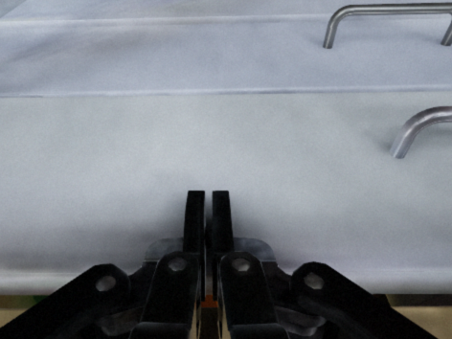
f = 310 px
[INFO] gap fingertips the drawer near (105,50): 215 mm.
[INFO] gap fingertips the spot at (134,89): 133 mm.
